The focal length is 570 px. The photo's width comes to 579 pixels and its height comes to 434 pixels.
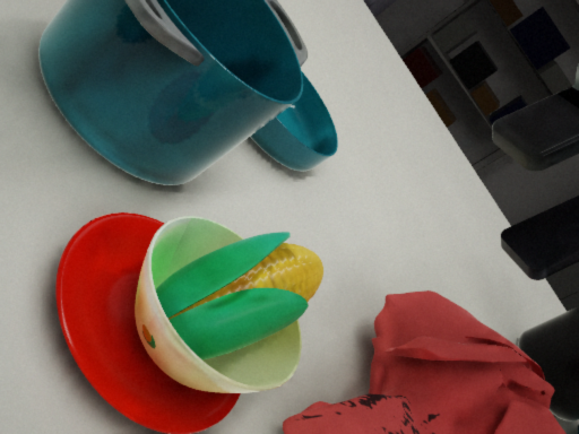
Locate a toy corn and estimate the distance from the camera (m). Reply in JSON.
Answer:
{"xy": [240, 309], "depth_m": 0.215}

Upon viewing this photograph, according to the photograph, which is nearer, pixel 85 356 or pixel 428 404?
pixel 85 356

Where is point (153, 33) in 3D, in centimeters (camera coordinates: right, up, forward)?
(-5.2, 7.0, 22.0)

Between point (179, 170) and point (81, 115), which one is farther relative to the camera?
point (179, 170)

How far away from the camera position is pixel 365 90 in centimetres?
74.3

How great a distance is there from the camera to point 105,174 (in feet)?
0.911

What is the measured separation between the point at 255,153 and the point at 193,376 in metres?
0.227

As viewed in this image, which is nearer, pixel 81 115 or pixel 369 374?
pixel 81 115

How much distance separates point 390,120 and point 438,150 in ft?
0.540

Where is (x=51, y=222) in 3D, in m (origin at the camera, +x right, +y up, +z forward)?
(-0.098, -0.002, 0.237)

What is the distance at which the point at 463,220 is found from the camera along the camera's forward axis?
782 millimetres

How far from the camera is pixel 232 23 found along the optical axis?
1.108ft

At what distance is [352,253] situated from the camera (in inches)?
17.69

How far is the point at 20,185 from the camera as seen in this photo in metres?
0.235

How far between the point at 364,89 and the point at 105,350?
59.0cm

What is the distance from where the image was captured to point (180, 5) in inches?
13.14

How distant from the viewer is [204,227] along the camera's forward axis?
258 mm

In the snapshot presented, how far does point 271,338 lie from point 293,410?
56 mm
